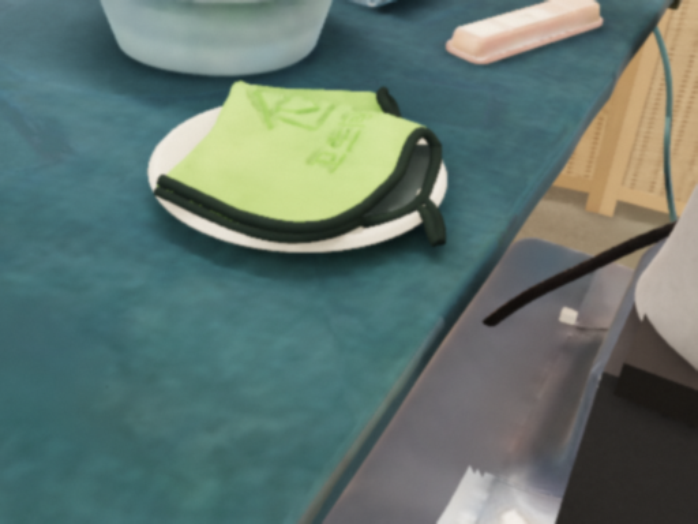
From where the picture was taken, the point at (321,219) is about 53 cm away.
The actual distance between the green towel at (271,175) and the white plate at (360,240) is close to 9 cm.
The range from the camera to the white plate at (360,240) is 53 cm.
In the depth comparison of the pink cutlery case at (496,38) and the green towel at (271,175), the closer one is the green towel.
